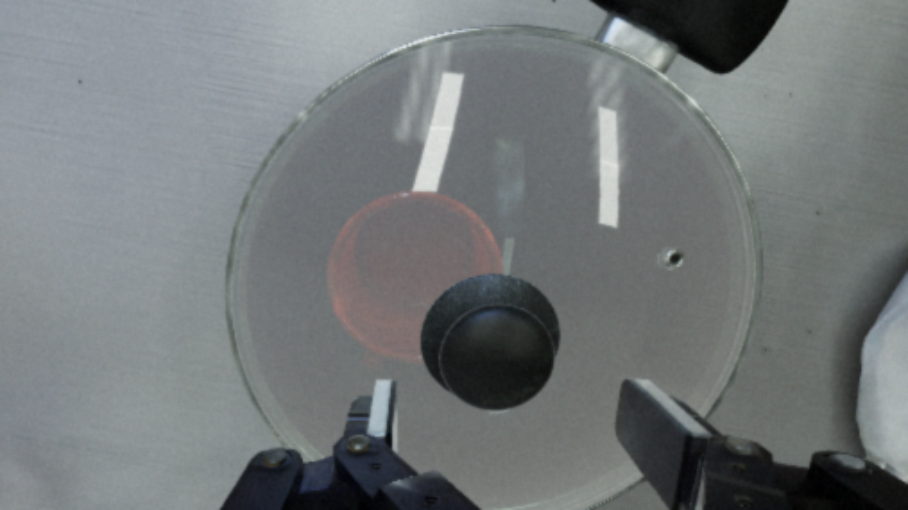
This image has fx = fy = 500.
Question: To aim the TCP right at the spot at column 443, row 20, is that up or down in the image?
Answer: Head up to aim at the spot at column 443, row 20.

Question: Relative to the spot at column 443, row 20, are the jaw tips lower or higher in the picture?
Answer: The jaw tips are lower in the picture.

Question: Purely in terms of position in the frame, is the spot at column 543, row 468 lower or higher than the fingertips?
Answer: In the frame, the spot at column 543, row 468 appears lower than the fingertips.

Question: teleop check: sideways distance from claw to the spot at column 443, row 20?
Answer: 15 mm left, more or less.

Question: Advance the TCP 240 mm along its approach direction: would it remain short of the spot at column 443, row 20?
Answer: Nope.

